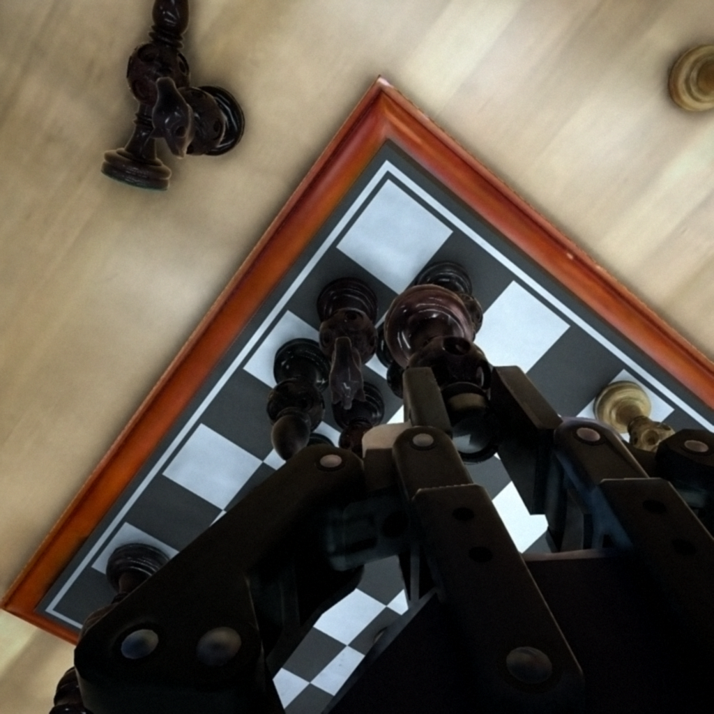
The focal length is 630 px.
1. how far is pixel [647, 326] from pixel [220, 288] in real life
Measure in cm. Just the number.
22.1
2. Please report the distance between the lens and pixel [674, 472]. Measure in cm. Just the number.
11.5
3. From where this photo was taken, how far away is pixel [46, 599] (cm)? Just the number.
37.4
4. Is the camera more than 18 cm away from pixel [220, 288]? Yes or no?
Yes.
5. How far away from the viewer does pixel [418, 111] sit (cm)? Just the number.
28.4
6. What's the straight distance from pixel [674, 472] over to pixel [629, 291] (cm)? Just the number.
22.5
